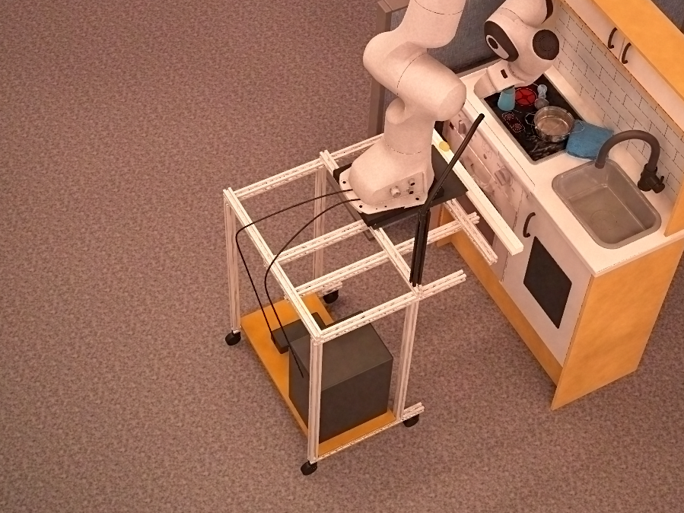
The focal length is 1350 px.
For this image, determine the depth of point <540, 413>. about 3.57 m
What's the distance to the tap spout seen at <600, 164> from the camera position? about 3.13 m
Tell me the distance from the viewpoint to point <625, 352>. about 3.53 m
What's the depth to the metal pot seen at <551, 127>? about 3.31 m
